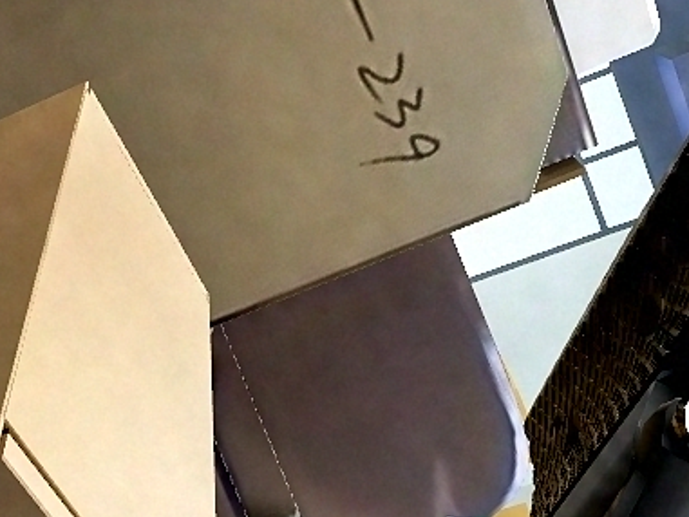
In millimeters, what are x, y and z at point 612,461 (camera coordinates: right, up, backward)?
(23, -18, -91)

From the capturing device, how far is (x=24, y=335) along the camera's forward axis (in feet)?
0.667

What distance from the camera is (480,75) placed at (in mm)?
454

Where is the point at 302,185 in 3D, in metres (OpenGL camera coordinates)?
(-0.023, 0.039, -0.469)

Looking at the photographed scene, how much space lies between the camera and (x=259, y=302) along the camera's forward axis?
50.5cm

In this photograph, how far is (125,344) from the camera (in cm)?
26.7

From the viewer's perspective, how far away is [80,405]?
8.69 inches

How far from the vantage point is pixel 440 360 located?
639 mm

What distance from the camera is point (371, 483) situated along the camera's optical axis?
0.645m

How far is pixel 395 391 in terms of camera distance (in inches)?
25.13

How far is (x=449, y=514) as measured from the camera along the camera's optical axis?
65.4 cm

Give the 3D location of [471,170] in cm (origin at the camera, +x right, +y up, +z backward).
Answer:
(6.3, 4.7, -48.3)
